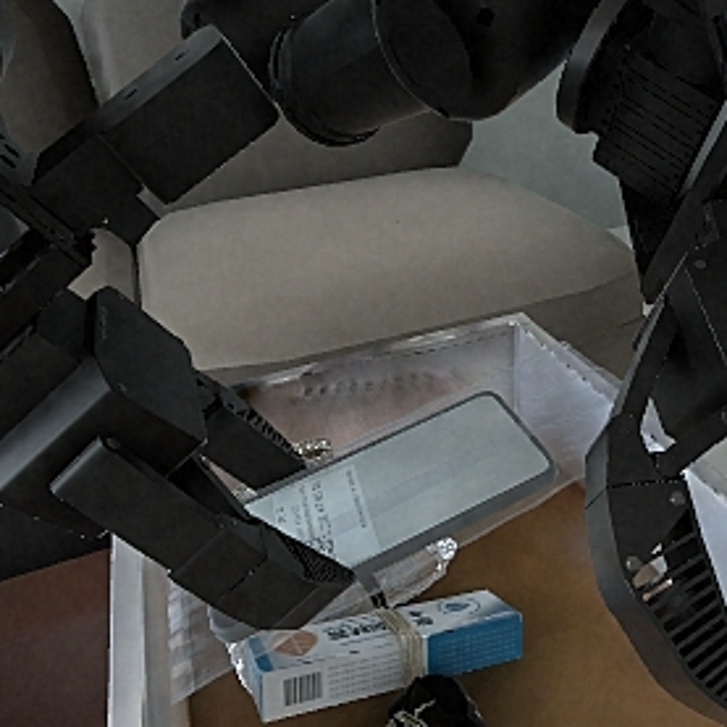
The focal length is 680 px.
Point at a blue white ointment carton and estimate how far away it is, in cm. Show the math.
Pixel: (318, 670)
Opposite edges: (249, 683), (522, 614)
Apparent size = √((522 - 249)² + (683 - 614)²) = 282 px
Real size ≈ 15.0 cm
Depth = focal length · real size / apparent size = 680 · 15.0 / 282 = 36.2 cm
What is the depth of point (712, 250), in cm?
19.7
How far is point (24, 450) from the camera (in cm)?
21.5
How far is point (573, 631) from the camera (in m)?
0.424
